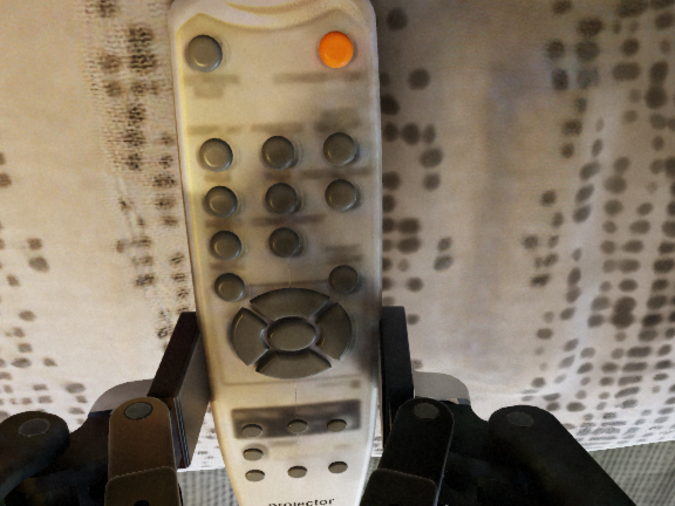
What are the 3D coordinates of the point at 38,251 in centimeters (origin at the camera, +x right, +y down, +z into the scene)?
(-8.8, -0.1, 20.4)

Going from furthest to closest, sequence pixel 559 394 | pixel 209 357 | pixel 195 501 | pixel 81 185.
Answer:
pixel 195 501 > pixel 559 394 > pixel 81 185 > pixel 209 357

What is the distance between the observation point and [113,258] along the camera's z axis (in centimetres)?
20.3

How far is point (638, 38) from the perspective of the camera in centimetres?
18.6

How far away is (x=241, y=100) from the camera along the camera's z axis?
0.145m

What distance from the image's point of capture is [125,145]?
0.186 metres

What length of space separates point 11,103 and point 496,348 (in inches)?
6.20

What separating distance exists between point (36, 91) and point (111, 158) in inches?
0.99

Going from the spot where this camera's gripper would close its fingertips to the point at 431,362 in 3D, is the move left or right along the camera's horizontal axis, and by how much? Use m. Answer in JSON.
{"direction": "right", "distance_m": 0.042}

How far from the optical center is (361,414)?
0.602 feet

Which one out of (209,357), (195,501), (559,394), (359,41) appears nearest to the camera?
(359,41)

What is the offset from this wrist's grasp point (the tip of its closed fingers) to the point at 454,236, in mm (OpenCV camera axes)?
(45, -28, 13)

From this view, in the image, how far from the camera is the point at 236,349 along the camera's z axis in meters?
0.168

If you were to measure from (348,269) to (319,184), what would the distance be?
0.022 meters

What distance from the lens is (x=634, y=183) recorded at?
20.0 cm

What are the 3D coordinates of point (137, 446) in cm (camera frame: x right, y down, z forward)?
(-3.7, 3.6, 12.9)

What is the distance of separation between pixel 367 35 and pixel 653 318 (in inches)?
5.54

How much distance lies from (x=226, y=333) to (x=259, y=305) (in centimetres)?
1.2

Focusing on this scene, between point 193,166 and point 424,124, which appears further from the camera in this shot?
point 424,124

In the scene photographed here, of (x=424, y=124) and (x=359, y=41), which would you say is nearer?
(x=359, y=41)

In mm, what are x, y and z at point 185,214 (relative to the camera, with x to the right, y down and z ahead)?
(-34, -9, 156)

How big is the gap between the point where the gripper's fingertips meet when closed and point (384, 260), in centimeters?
3.6

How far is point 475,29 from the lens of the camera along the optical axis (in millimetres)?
181

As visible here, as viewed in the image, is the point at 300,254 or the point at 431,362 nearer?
the point at 300,254

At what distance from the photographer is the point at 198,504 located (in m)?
0.485

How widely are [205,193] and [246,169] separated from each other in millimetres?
11

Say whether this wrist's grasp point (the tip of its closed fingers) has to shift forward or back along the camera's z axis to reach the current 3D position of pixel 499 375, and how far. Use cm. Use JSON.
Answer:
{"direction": "forward", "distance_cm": 3.8}
